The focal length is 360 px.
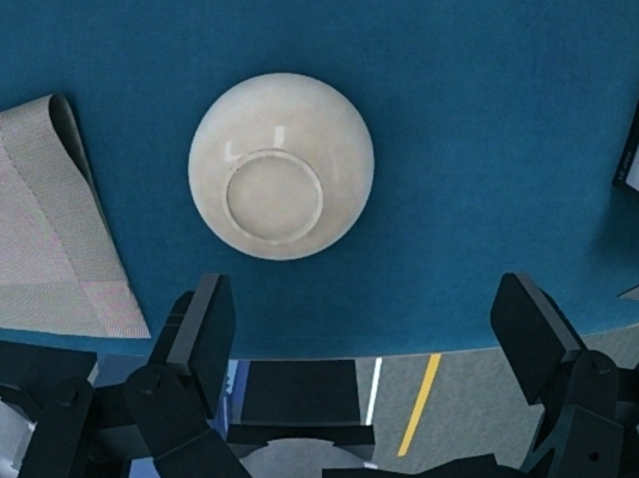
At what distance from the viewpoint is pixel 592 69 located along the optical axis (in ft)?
0.617

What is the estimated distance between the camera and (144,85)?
0.654 ft

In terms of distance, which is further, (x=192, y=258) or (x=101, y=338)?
(x=101, y=338)

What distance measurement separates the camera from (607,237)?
255 millimetres

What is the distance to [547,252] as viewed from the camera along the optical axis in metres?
0.263

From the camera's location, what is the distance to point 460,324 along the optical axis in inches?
11.79

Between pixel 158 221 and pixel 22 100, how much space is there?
0.150 metres

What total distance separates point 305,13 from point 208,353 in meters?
0.189

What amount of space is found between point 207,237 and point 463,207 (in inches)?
7.30

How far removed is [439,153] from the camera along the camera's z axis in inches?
8.86

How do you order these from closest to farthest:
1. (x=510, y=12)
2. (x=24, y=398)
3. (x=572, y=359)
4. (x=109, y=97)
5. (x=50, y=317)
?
(x=572, y=359) → (x=510, y=12) → (x=109, y=97) → (x=50, y=317) → (x=24, y=398)

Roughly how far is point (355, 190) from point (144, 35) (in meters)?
0.164

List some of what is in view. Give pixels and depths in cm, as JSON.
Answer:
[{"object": "cream bowl", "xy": [304, 155], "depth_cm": 17.0}, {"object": "grey placemat", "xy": [14, 215], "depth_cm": 22.9}]

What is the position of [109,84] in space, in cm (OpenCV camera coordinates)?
(-13.8, -10.4, 19.7)

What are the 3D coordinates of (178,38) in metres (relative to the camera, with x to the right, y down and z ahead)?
(-0.085, -0.123, 0.187)

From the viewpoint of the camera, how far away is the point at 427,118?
0.214 metres

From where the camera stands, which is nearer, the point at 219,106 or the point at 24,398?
the point at 219,106

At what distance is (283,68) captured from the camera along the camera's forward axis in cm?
19.9
